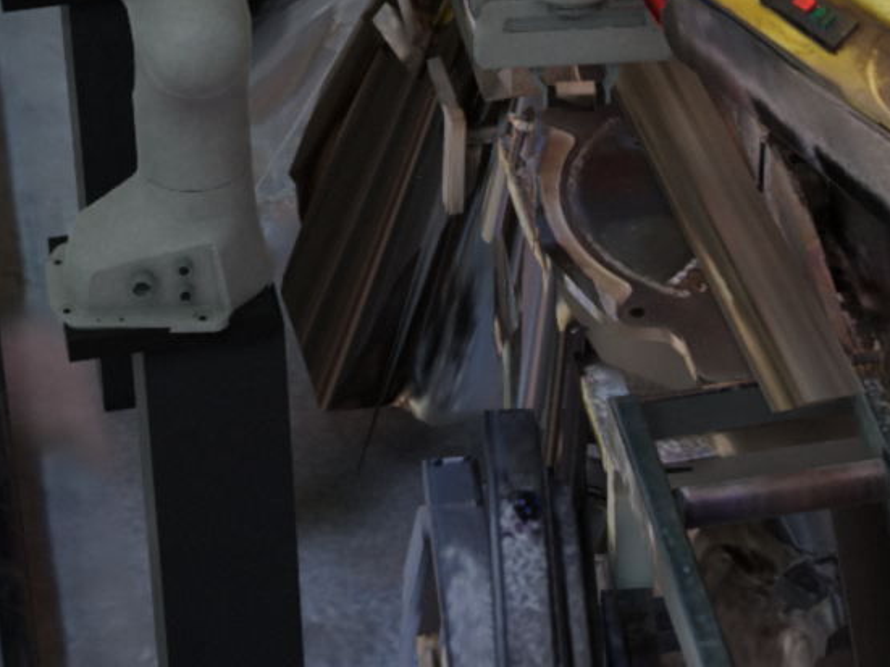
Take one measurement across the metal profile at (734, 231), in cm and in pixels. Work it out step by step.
Physical size ≈ 8.5 cm
Opposite edges: (693, 253), (771, 213)
Apparent size = sqrt((771 - 693)^2 + (253 - 213)^2) = 88 px
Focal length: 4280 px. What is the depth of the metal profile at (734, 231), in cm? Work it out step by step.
Distance = focal length * physical size / apparent size = 4280 * 8.5 / 88 = 413.4 cm
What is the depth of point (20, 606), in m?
4.609
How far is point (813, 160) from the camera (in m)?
3.960
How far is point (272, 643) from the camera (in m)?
4.422
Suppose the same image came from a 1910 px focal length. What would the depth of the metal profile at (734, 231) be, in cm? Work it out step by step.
Distance = focal length * physical size / apparent size = 1910 * 8.5 / 88 = 184.5 cm
